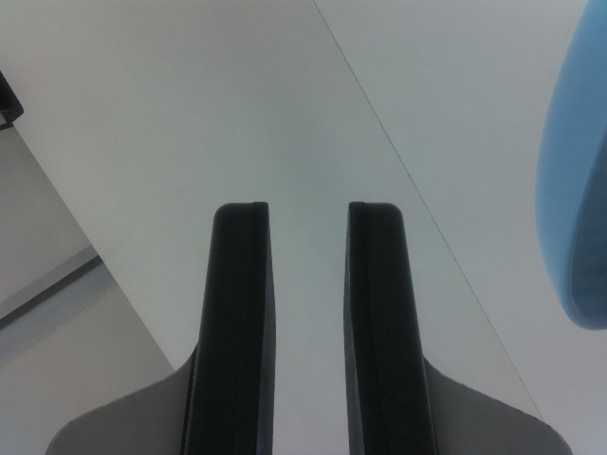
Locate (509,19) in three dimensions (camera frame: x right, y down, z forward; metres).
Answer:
(0.125, -0.126, 0.437)

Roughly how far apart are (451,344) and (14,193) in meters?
0.669

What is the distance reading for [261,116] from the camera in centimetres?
63.3

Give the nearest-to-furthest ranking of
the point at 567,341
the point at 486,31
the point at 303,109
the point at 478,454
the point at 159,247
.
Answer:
the point at 478,454 → the point at 486,31 → the point at 567,341 → the point at 303,109 → the point at 159,247

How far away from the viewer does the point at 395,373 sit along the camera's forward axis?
0.066 meters

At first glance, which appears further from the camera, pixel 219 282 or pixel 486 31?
pixel 486 31

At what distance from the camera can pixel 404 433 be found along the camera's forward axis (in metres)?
0.061

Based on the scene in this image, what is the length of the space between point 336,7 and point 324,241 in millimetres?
228

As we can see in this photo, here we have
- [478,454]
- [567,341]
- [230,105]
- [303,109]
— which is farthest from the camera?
[230,105]

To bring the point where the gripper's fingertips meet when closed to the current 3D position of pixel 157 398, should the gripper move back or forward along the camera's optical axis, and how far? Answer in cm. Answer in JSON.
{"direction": "back", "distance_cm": 2.4}

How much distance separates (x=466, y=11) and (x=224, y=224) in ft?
1.345

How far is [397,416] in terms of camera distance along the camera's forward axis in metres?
0.062

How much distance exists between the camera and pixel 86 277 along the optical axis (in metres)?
1.022

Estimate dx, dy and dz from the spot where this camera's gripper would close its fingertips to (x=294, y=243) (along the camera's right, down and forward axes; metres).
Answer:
(-0.009, 0.011, 0.607)

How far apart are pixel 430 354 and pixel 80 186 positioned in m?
0.528

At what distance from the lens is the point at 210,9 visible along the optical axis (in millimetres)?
604

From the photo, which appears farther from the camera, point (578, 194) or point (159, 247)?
point (159, 247)

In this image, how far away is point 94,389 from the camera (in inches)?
39.33

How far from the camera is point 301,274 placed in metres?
0.720

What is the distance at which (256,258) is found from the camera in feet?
0.254

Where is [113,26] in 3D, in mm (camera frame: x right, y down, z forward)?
(-187, -198, 707)

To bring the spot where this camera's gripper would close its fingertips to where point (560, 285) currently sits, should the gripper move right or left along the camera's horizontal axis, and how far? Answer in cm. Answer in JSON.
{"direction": "right", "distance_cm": 6.4}

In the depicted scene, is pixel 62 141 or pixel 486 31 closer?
pixel 486 31

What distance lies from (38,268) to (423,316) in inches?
23.66

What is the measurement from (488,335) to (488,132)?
0.185 metres

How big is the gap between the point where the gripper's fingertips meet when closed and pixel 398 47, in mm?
432

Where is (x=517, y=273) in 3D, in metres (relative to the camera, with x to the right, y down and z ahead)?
(0.159, 0.034, 0.537)
